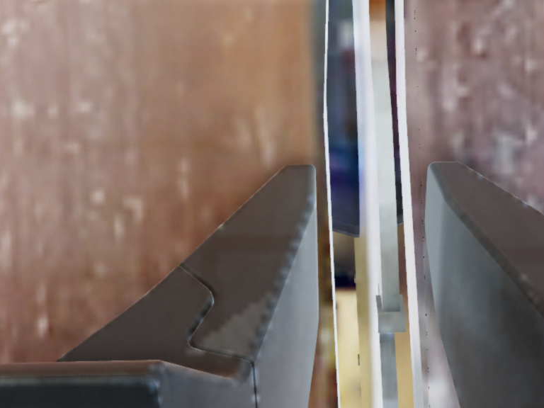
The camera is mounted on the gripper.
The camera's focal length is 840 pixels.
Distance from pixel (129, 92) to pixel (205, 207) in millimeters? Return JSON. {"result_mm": 21}
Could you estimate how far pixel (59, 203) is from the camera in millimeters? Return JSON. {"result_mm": 132}
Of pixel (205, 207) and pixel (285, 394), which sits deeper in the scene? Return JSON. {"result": "pixel (205, 207)"}
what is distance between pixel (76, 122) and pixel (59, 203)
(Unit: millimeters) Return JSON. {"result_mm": 13}
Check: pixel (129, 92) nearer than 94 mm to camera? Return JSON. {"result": false}
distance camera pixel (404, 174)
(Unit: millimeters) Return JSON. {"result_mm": 140}
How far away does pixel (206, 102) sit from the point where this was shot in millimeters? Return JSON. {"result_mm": 129}
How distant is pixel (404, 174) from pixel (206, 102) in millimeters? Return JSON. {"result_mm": 36}
